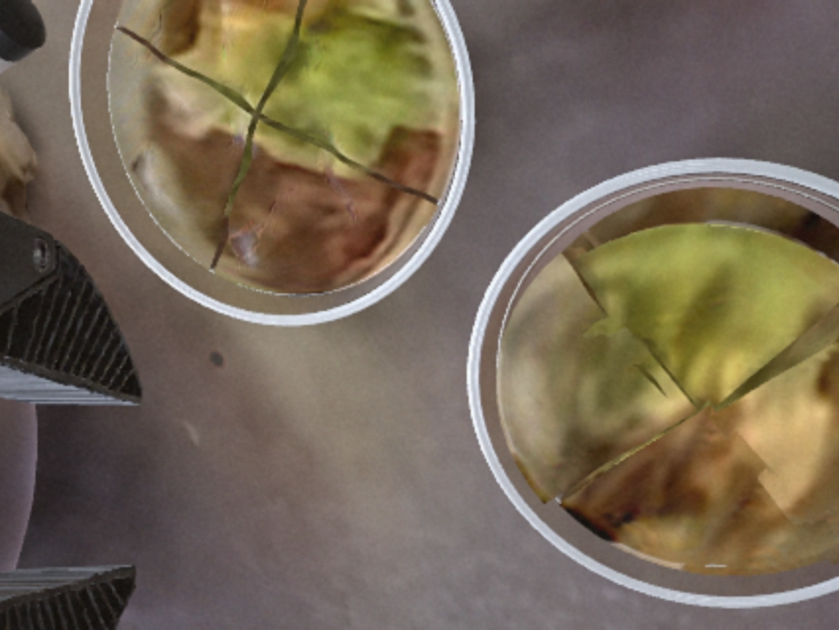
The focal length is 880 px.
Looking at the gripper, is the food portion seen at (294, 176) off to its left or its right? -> right
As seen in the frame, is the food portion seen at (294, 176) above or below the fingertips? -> above
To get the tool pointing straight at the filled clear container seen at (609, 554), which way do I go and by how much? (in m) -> right 0.124m, down 0.023m
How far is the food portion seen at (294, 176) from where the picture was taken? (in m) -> 0.302m
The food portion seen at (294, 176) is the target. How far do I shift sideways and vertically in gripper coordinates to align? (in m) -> right 0.022m, up 0.104m
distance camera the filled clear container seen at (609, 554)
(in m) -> 0.300m
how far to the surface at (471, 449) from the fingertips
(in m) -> 0.232m
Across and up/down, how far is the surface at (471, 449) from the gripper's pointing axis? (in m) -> right 0.074m, up 0.016m
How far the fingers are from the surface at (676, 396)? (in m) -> 0.182m
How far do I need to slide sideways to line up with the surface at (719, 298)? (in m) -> right 0.155m
